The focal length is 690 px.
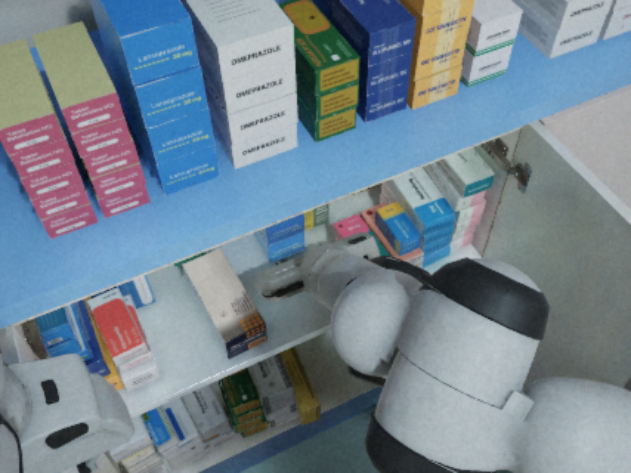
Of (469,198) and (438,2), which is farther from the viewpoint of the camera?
(469,198)

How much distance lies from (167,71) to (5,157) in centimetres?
32.4

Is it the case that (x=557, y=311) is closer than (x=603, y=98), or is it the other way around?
(x=603, y=98)

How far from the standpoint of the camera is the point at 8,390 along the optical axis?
0.49m

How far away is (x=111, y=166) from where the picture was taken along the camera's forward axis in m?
0.80

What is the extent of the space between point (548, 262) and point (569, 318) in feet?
0.33

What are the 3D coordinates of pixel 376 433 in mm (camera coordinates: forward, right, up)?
(597, 53, -172)

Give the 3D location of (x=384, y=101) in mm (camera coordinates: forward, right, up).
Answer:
(943, 96, 186)

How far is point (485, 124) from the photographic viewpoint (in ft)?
3.13

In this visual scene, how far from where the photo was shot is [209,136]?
83.5cm

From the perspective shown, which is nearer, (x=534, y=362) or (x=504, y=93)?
(x=504, y=93)

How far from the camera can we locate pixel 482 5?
0.94m

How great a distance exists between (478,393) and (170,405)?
970 millimetres

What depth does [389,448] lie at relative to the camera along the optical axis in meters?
0.58

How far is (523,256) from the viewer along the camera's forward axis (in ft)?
3.89

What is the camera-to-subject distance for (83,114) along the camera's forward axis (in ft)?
2.41

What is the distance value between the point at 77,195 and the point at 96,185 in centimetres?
2.5

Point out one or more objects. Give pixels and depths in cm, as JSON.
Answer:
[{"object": "beige box", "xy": [244, 318], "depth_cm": 117.4}]
